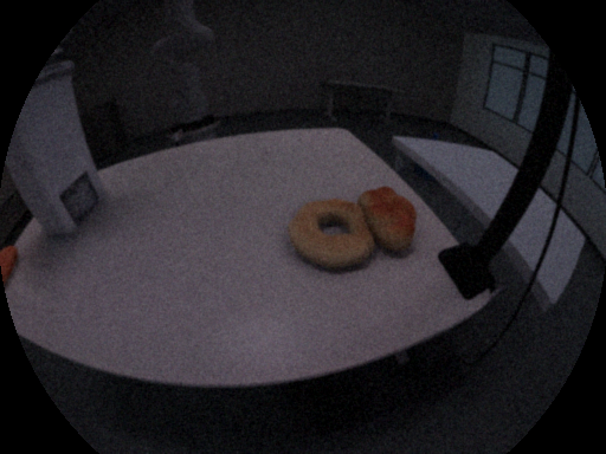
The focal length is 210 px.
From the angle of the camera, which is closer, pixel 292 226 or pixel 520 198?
pixel 520 198

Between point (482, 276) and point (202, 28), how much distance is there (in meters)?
0.985

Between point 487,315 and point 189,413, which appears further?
point 487,315

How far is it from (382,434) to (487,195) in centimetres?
90.5

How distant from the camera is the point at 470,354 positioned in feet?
2.235

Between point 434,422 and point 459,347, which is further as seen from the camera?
point 459,347

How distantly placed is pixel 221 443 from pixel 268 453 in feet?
0.606

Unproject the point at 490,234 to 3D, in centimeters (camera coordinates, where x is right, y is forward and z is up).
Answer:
(19.9, 16.1, -0.8)

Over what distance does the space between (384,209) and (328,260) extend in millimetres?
91

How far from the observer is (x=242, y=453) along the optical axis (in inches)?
17.23

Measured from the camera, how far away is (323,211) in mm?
258

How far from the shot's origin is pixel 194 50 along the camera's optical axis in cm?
49.8

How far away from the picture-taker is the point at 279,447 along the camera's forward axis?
47.4 cm

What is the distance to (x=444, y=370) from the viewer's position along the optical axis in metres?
0.360

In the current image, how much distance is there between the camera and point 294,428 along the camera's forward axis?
0.539 m

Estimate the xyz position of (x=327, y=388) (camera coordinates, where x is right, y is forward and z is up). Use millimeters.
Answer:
(54, 368, -357)

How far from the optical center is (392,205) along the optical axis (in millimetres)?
237
